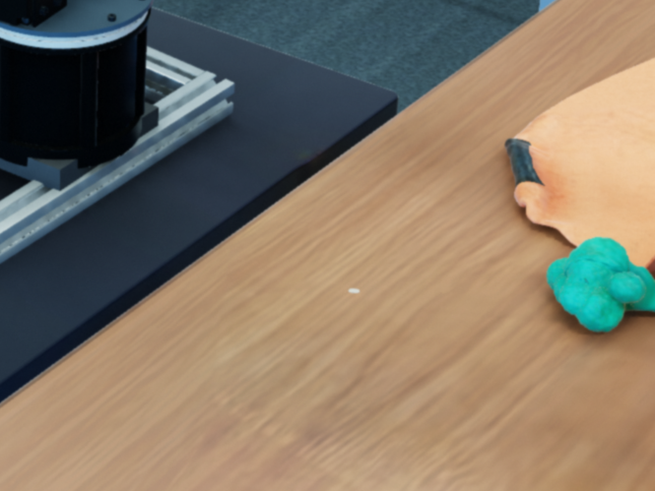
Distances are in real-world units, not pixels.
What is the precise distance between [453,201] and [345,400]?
0.620 feet

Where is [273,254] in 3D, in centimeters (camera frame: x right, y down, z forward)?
(-2.6, 0.4, 136.8)

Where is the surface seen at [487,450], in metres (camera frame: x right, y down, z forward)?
(0.070, 0.090, 1.239)

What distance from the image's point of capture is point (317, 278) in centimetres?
135.1

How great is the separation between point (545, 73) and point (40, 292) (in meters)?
0.315

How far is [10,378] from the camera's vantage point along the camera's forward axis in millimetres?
1350

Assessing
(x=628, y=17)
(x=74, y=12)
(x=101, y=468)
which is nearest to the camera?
(x=101, y=468)

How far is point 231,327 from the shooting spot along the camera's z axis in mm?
1311

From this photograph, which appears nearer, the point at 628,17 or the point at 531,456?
the point at 531,456

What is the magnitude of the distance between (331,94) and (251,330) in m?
0.325

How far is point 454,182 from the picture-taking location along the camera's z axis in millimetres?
1437

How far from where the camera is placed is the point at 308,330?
1312 mm

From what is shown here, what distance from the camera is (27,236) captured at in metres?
1.447

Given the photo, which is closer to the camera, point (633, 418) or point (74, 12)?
point (633, 418)

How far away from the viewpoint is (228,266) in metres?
1.356

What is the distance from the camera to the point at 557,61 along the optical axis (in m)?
1.557

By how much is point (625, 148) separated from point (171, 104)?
25.1 cm
